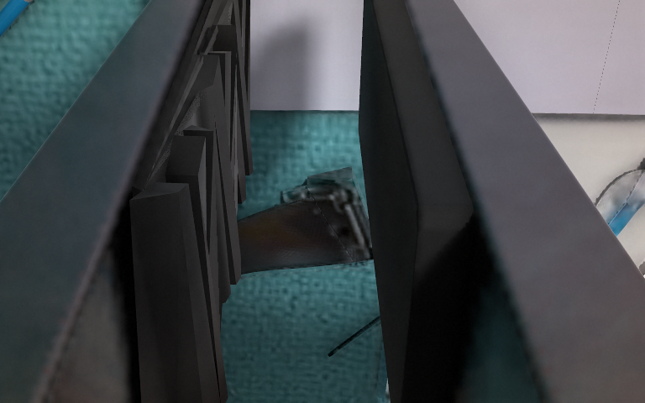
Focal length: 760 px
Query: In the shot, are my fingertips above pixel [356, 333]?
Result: Yes.
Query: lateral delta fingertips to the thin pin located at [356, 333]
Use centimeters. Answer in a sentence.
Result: To be in line with the thin pin located at [356, 333], the fingertips should slide 1.0 cm right.
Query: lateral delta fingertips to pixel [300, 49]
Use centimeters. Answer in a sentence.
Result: To be in line with pixel [300, 49], the fingertips should slide 0.1 cm left.
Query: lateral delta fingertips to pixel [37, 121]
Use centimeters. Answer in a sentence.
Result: To be in line with pixel [37, 121], the fingertips should slide 4.8 cm left.
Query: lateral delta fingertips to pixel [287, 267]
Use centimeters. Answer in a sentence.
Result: To be in line with pixel [287, 267], the fingertips should slide 0.4 cm left.
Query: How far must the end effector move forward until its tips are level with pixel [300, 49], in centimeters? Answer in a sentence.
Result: Only counting the approach direction, pixel [300, 49] is forward of the fingertip plane by 3.3 cm.
